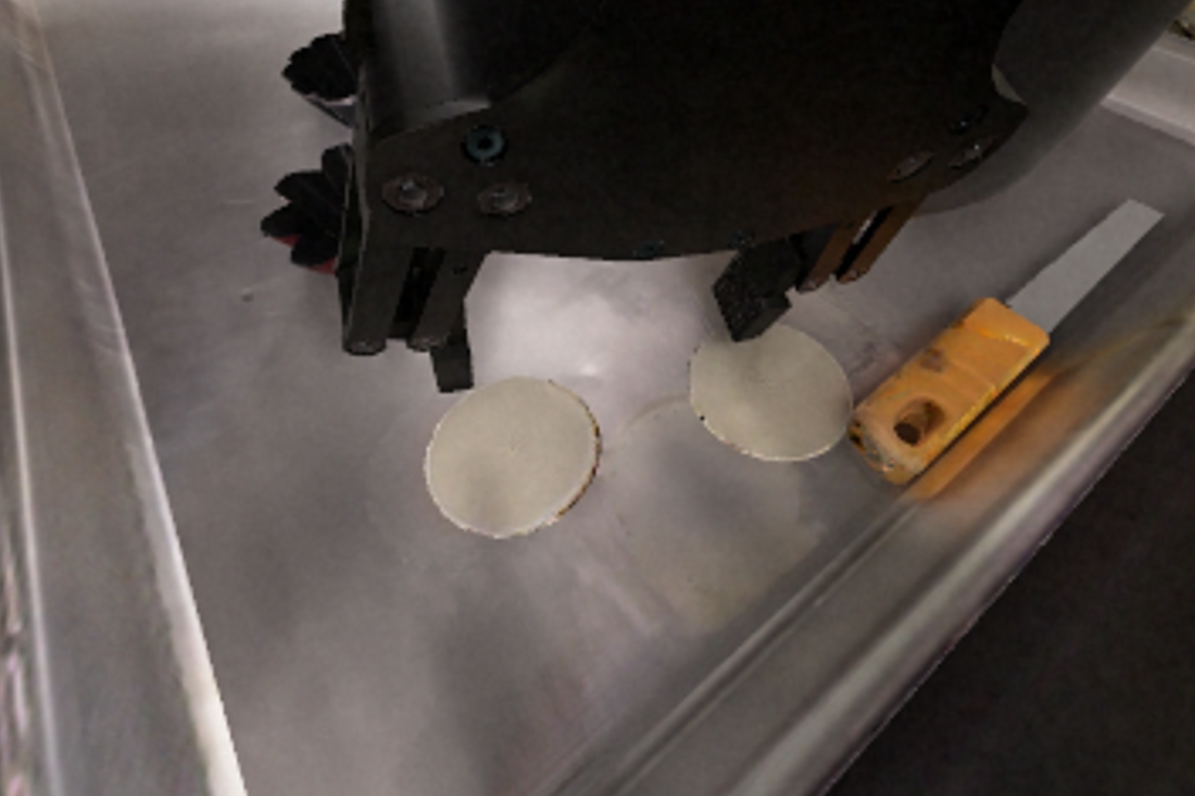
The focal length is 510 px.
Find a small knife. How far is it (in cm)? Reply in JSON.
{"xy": [942, 367], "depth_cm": 13.5}
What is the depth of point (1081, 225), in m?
0.180
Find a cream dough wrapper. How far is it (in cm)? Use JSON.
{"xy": [743, 404], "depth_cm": 14.0}
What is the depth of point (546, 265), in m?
0.173
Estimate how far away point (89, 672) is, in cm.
9.3
